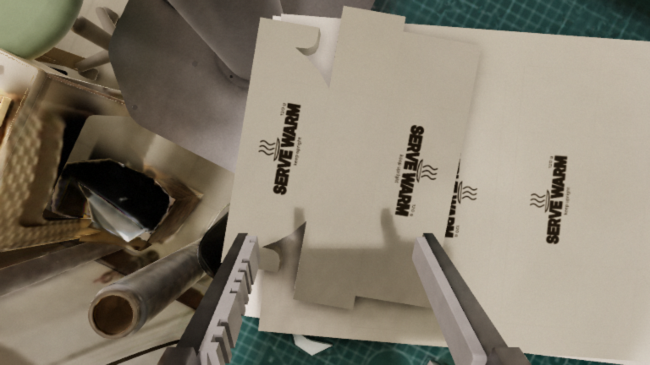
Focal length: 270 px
[INFO] proximity winner the stretch film roll near x=164, y=286 vs the white scrap near x=300, y=340: white scrap
[INFO] proximity winner the dark cord near x=125, y=358 vs the spot at pixel x=393, y=341: spot at pixel x=393, y=341
[INFO] proximity winner the spot at pixel x=620, y=261 vs the spot at pixel x=143, y=125: spot at pixel x=620, y=261
[INFO] proximity winner the spot at pixel x=577, y=239 vs the spot at pixel x=56, y=143: spot at pixel x=577, y=239
